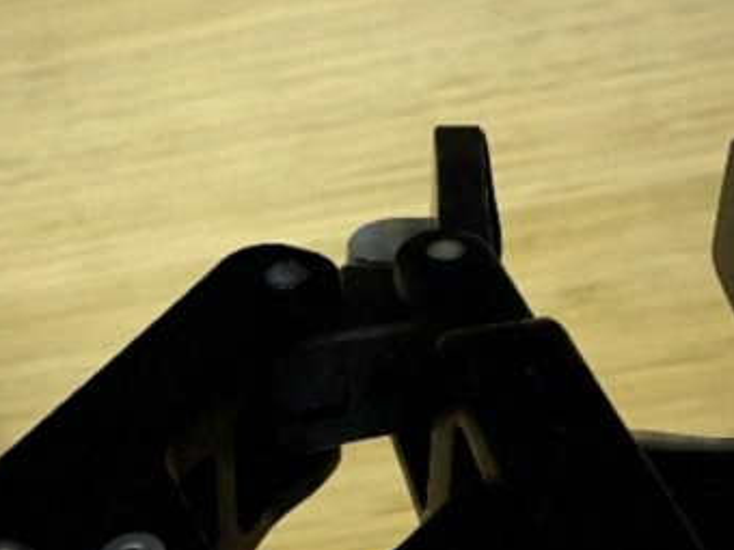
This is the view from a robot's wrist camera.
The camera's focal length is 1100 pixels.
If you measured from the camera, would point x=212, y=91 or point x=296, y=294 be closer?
Point x=296, y=294.
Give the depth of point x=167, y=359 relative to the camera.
Approximately 0.108 meters.
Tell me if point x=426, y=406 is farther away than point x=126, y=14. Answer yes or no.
No.
